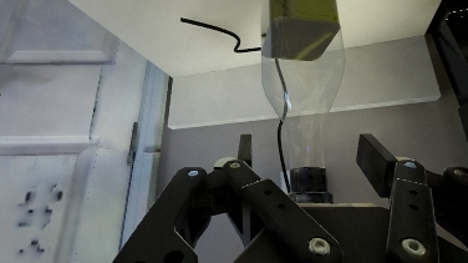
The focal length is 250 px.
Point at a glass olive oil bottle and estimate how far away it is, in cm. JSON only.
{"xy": [299, 23], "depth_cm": 18.3}
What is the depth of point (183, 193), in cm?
9.7
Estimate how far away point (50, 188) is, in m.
0.515
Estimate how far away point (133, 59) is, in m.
0.616
